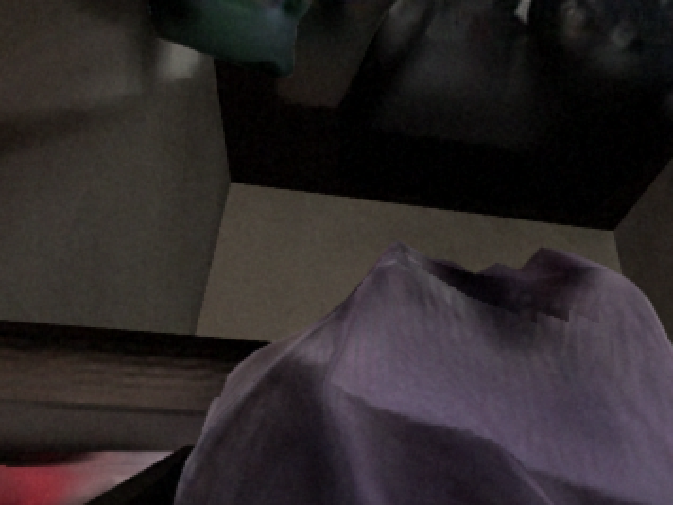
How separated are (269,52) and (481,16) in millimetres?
150

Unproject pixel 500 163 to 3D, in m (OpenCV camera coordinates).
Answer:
(0.146, -0.078, 0.497)

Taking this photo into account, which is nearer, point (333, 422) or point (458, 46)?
point (333, 422)

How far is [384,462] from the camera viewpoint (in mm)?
78

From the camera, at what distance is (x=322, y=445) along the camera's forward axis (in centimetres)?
9.4

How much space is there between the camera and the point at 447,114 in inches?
18.17

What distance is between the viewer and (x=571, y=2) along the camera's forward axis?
43.2 centimetres

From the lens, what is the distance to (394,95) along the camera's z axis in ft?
1.496

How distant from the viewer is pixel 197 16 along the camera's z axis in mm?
382

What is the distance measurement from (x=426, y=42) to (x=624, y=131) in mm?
195

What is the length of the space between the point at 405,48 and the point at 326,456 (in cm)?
40.8

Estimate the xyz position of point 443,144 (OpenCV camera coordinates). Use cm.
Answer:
(9.3, -9.1, 48.5)

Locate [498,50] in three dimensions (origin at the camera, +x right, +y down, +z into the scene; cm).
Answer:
(12.4, -15.3, 42.5)

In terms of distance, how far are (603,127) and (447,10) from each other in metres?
0.181

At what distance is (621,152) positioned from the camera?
1.573 feet

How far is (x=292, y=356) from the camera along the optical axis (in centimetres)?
8.8

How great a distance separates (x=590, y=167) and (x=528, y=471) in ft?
1.607

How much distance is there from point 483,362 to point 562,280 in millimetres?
17

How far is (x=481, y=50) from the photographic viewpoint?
42.1 centimetres
